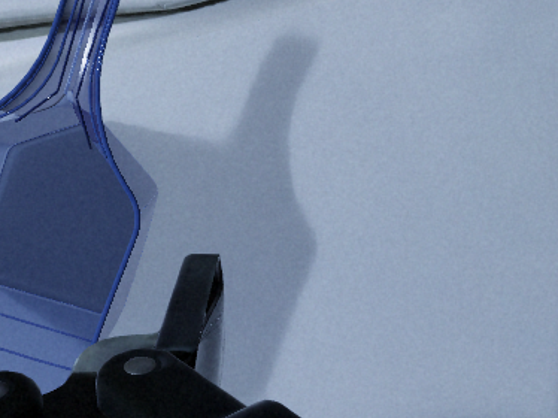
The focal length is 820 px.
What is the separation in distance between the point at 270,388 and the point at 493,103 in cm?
13.1

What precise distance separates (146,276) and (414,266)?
0.097 meters

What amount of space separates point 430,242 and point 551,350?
2.40 inches

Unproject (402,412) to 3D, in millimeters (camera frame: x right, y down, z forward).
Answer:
(46, 76, 304)

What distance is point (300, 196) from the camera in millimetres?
295

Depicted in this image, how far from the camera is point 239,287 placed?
29.9 centimetres

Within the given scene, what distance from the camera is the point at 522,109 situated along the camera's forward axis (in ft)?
0.960

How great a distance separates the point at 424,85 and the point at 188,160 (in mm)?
88

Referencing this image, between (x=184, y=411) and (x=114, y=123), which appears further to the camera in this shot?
(x=114, y=123)

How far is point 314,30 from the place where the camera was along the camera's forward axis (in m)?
0.295

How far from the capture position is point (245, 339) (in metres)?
0.301

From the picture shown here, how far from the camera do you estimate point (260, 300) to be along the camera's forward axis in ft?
0.983

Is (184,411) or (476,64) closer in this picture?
(184,411)

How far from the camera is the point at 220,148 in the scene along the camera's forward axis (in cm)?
29.4

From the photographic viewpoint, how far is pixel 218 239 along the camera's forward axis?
0.975 feet

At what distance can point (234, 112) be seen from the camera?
0.962 ft

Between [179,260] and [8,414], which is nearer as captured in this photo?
[8,414]

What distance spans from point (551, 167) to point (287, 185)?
0.095m

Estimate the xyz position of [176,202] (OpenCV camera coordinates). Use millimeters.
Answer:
(-36, -2, 296)

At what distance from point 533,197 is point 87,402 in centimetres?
21.9

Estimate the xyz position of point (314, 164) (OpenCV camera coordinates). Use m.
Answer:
(0.013, -0.016, 0.294)
